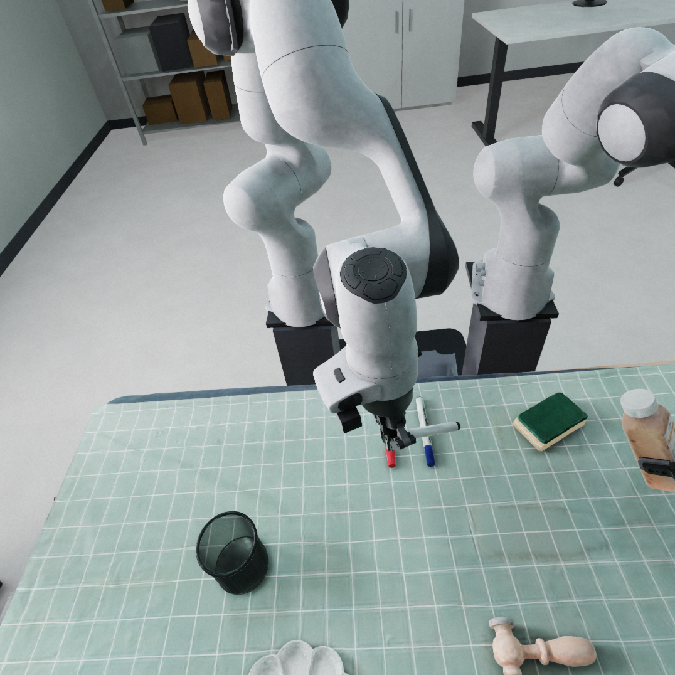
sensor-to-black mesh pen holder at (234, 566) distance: 734 millimeters
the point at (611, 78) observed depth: 567 millimeters
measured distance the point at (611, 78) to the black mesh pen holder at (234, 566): 866 millimeters
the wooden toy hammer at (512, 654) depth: 604 millimeters
